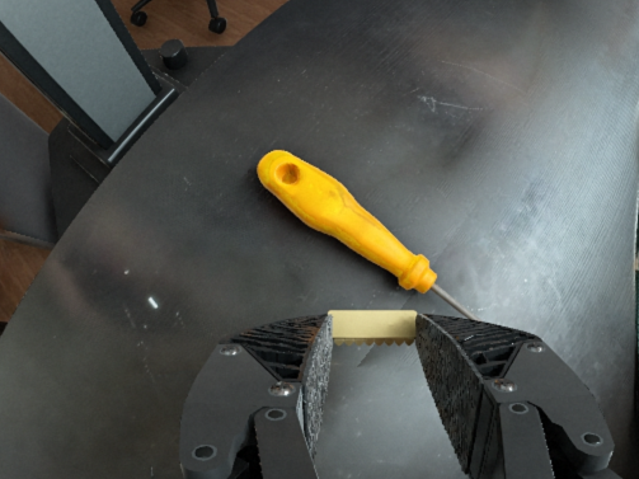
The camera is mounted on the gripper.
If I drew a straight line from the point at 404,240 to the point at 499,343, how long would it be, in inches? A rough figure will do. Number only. 4
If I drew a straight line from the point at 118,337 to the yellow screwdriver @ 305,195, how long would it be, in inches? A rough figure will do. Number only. 5
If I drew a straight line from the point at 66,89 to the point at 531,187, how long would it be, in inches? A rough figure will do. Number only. 22
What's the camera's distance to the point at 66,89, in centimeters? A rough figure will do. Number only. 47
